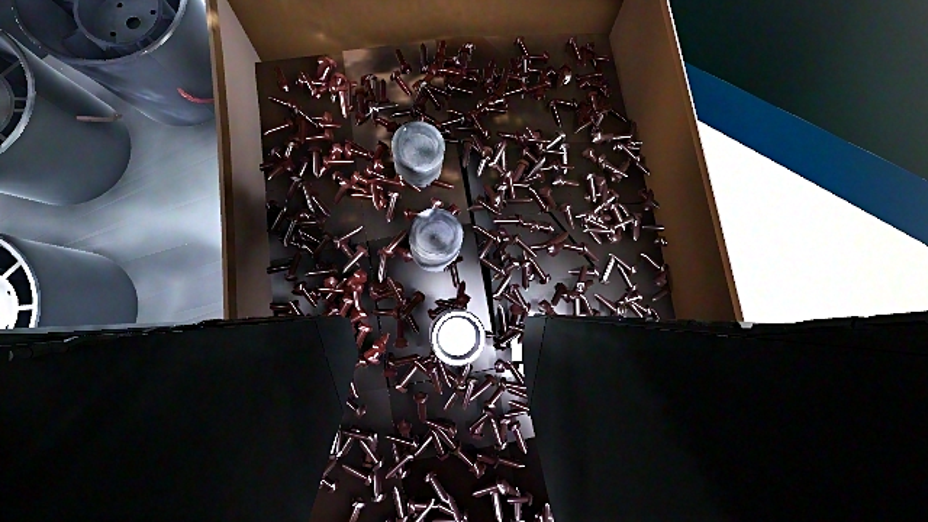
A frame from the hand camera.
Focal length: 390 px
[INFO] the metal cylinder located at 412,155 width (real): 1.7 cm
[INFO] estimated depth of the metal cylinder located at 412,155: 13.6 cm
